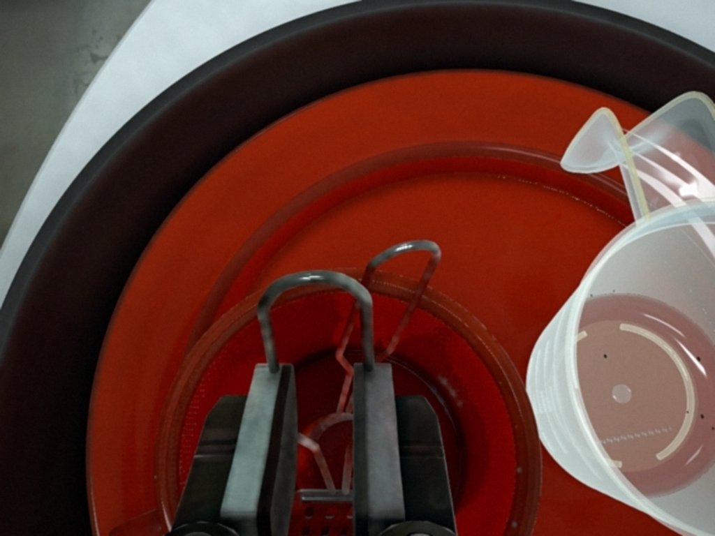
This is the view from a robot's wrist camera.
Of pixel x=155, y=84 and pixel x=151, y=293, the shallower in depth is pixel x=151, y=293.
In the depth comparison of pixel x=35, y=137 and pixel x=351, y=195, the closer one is pixel x=351, y=195.
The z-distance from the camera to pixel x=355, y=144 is 0.262 m.
